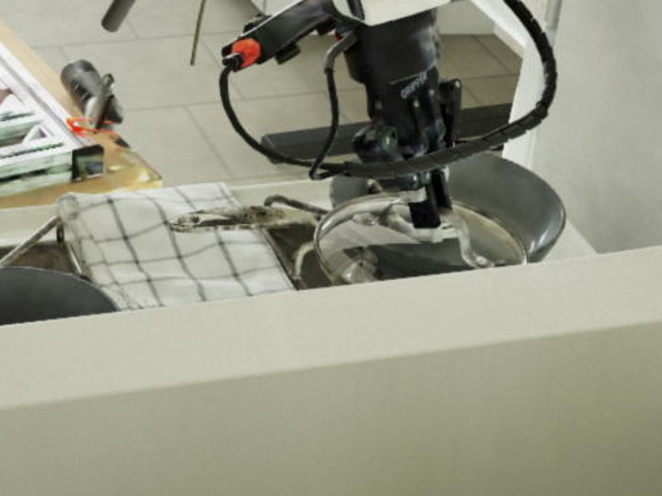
Q: Let me know the depth of point (x=139, y=215).
A: I'd say 1.76 m.
Q: Let me know the depth of point (x=256, y=44).
A: I'd say 1.43 m.
Q: Let me know the depth of point (x=218, y=351).
A: I'd say 1.17 m.
Q: Let me know the depth of point (x=580, y=275).
A: I'd say 1.27 m.
Q: Let me know the depth of point (x=231, y=347).
A: I'd say 1.17 m.
Q: Let me know the depth of point (x=630, y=54).
A: I'd say 1.78 m.
